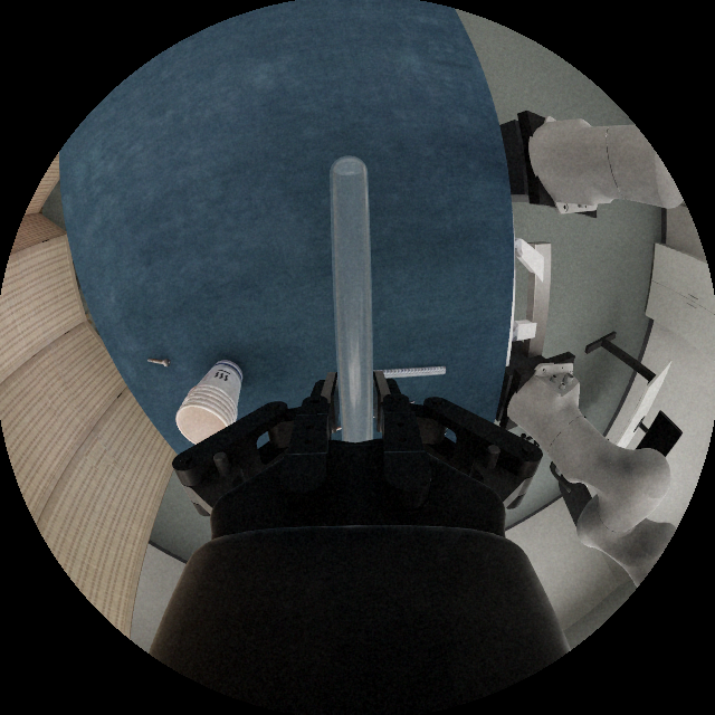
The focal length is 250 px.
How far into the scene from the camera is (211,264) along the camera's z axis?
0.914ft

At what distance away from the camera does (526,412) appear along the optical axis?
43.2cm

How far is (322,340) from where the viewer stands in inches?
14.17

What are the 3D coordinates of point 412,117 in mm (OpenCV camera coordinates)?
(73, -318, 217)

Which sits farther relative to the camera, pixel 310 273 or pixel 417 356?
pixel 417 356

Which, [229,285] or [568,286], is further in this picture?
[568,286]

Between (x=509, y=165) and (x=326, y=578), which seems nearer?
(x=326, y=578)

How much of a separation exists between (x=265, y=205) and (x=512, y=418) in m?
0.618

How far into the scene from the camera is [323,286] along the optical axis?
1.056 ft

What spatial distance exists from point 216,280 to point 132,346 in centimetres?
21.2

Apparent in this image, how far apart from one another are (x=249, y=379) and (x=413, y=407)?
325 mm

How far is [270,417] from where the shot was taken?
9.9 centimetres

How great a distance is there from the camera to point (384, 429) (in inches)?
3.19

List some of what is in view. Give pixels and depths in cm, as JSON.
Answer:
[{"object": "clear tube", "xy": [345, 292], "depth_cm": 12.3}, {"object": "clear ridged rod", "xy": [399, 371], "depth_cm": 39.4}]

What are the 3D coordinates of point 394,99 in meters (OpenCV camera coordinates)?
(0.049, -0.340, 0.201)

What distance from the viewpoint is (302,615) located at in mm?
14

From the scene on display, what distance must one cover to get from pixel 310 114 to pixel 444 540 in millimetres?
378

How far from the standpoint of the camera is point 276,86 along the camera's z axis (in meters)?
0.170
